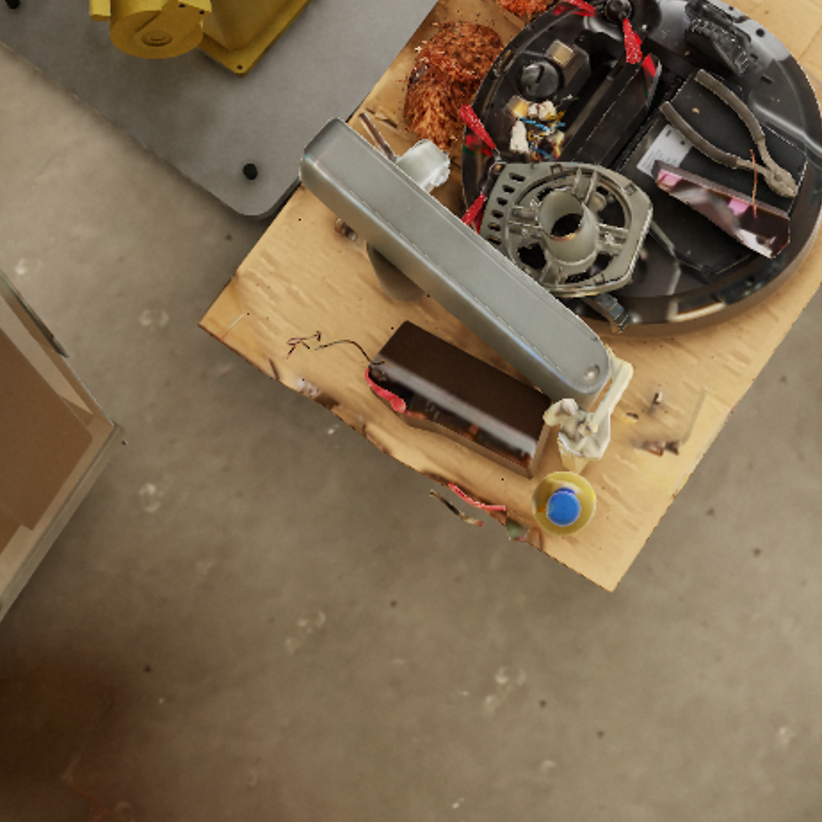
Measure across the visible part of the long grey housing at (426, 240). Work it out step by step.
Actual size: about 34.0 cm
Edges: (309, 142), (601, 388)
Size in pixels = sqrt((601 - 309)^2 + (388 - 142)^2) = 382 px
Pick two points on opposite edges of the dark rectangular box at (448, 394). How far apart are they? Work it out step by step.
Actual size: about 20.3 cm
Edges: (346, 339), (544, 445)
Size in pixels = sqrt((544 - 346)^2 + (445 - 339)^2) = 225 px
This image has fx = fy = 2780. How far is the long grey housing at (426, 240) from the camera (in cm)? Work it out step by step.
Depth = focal length * actual size / size in pixels = 2780 * 34.0 / 382 = 247.4 cm
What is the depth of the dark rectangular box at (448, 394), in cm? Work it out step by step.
Depth = focal length * actual size / size in pixels = 2780 * 20.3 / 225 = 250.8 cm
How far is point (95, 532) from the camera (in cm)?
297.8
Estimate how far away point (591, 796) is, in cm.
286.2
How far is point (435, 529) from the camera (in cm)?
296.6
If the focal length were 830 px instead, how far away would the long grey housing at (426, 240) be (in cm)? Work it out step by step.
Depth = focal length * actual size / size in pixels = 830 * 34.0 / 382 = 73.9 cm
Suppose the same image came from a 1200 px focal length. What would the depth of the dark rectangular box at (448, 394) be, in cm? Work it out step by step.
Depth = focal length * actual size / size in pixels = 1200 * 20.3 / 225 = 108.3 cm
